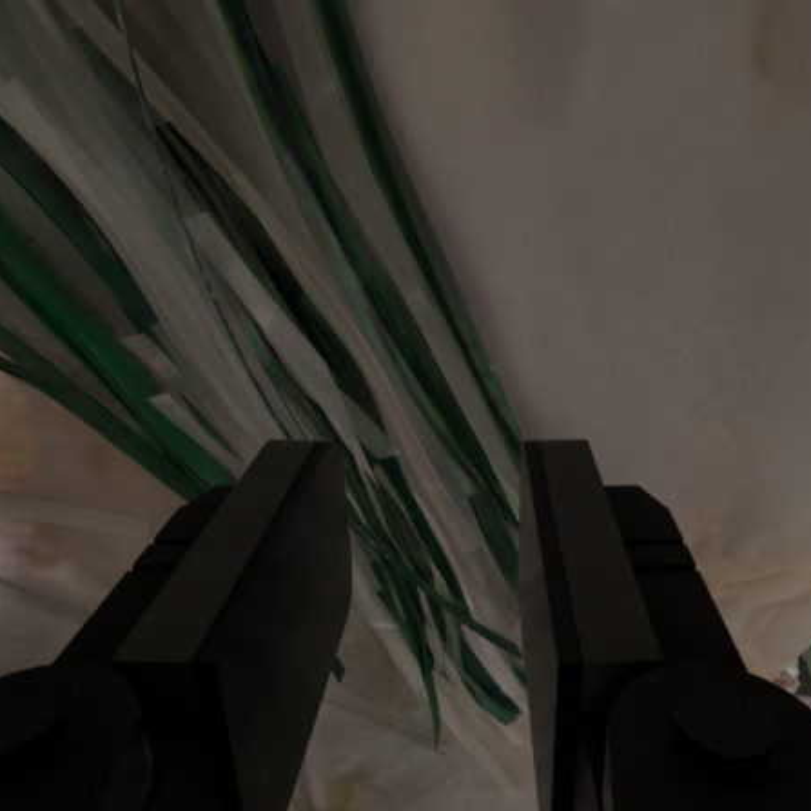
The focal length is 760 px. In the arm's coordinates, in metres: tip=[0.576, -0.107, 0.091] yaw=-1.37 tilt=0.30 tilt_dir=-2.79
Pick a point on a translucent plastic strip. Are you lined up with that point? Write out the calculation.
Translucent plastic strip: at (187, 124)
Going straight down, the gripper lands at: (438, 65)
Error right in the image ≈ -0.068 m
Error up in the image ≈ -0.010 m
Image right, in the arm's axes = (cos(yaw), sin(yaw)) = (cos(-1.37), sin(-1.37)) = (0.199, -0.980)
Image up, in the arm's axes = (-sin(yaw), cos(yaw)) = (0.980, 0.199)
Move = error right × image right + error up × image up = -0.068 × (0.199, -0.980) + (-0.010) × (0.980, 0.199) = (-0.023, 0.065) m
New position = tip + move = (0.576, -0.107) + (-0.023, 0.065) = (0.553, -0.042) m
Length of the move = √((-0.023)² + 0.065²) = 0.069 m
Lined up (within 0.02 m)? 0.069 ≥ 0.02, so no
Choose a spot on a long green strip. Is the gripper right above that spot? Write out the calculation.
Long green strip: at (267, 107)
Going straight down, the gripper lands at: (438, 65)
Error right in the image ≈ -0.046 m
Error up in the image ≈ -0.006 m
Image right, in the arm's axes = (cos(yaw), sin(yaw)) = (cos(-1.37), sin(-1.37)) = (0.199, -0.980)
Image up, in the arm's axes = (-sin(yaw), cos(yaw)) = (0.980, 0.199)
Move = error right × image right + error up × image up = -0.046 × (0.199, -0.980) + (-0.006) × (0.980, 0.199) = (-0.015, 0.044) m
New position = tip + move = (0.576, -0.107) + (-0.015, 0.044) = (0.561, -0.063) m
Length of the move = √((-0.015)² + 0.044²) = 0.046 m
Lined up (within 0.02 m)? 0.046 ≥ 0.02, so no
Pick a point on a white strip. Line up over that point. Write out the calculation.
White strip: at (97, 521)
Going straight down, the gripper lands at: (438, 65)
Error right in the image ≈ -0.152 m
Error up in the image ≈ -0.177 m
Image right, in the arm's axes = (cos(yaw), sin(yaw)) = (cos(-1.37), sin(-1.37)) = (0.199, -0.980)
Image up, in the arm's axes = (-sin(yaw), cos(yaw)) = (0.980, 0.199)
Move = error right × image right + error up × image up = -0.152 × (0.199, -0.980) + (-0.177) × (0.980, 0.199) = (-0.204, 0.114) m
New position = tip + move = (0.576, -0.107) + (-0.204, 0.114) = (0.372, 0.007) m
Length of the move = √((-0.204)² + 0.114²) = 0.234 m
Lined up already (within 0.02 m)? 0.234 ≥ 0.02, so no
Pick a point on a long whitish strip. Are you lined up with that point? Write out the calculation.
Long whitish strip: at (17, 49)
Going straight down, the gripper lands at: (438, 65)
Error right in the image ≈ -0.111 m
Error up in the image ≈ 0.006 m
Image right, in the arm's axes = (cos(yaw), sin(yaw)) = (cos(-1.37), sin(-1.37)) = (0.199, -0.980)
Image up, in the arm's axes = (-sin(yaw), cos(yaw)) = (0.980, 0.199)
Move = error right × image right + error up × image up = -0.111 × (0.199, -0.980) + 0.006 × (0.980, 0.199) = (-0.016, 0.110) m
New position = tip + move = (0.576, -0.107) + (-0.016, 0.110) = (0.560, 0.003) m
Length of the move = √((-0.016)² + 0.110²) = 0.111 m
Lined up (within 0.02 m)? 0.111 ≥ 0.02, so no
